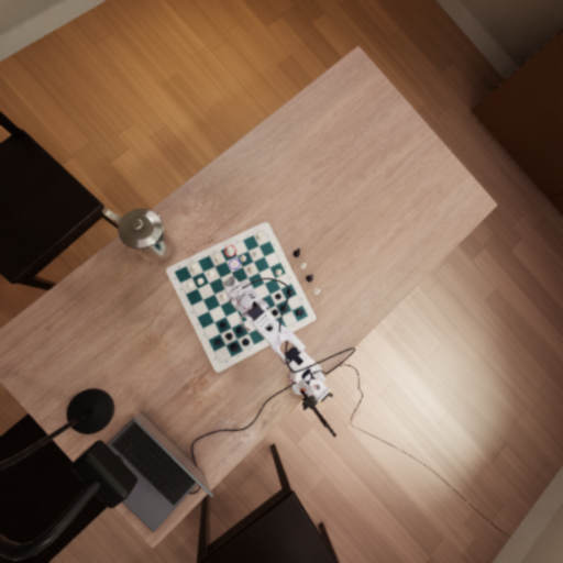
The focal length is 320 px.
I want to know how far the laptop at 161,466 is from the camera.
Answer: 90 cm
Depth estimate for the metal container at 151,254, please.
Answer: 86 cm
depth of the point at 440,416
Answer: 183 cm
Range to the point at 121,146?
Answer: 174 cm
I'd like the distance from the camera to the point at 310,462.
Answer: 169 cm
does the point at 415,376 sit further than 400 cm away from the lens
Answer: No
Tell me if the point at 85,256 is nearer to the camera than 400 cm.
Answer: Yes
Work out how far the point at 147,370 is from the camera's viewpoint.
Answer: 94 cm
